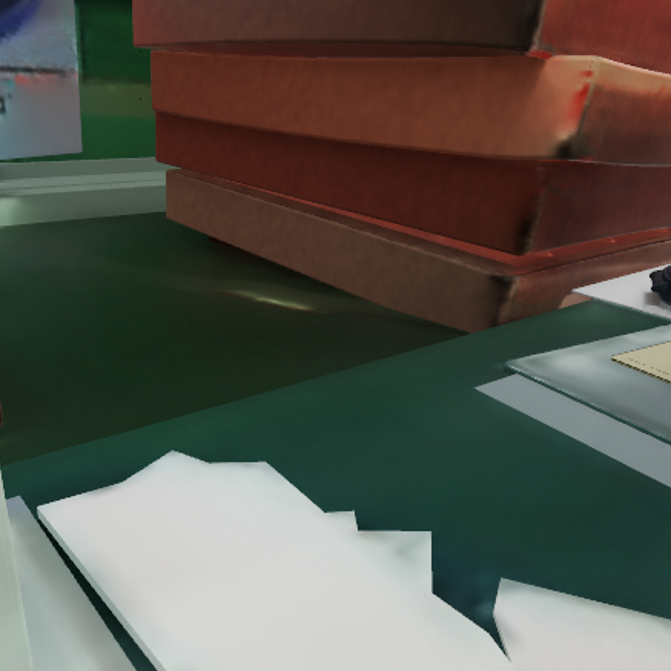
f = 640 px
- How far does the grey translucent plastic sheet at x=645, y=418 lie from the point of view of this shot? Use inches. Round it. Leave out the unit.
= 8
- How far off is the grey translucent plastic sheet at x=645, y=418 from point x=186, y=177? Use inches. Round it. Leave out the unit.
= 15
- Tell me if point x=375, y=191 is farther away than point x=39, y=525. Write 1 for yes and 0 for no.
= 1
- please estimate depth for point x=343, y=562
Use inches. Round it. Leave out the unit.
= 5
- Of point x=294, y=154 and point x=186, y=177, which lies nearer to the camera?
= point x=294, y=154
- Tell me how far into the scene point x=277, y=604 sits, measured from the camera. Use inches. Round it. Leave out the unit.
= 5
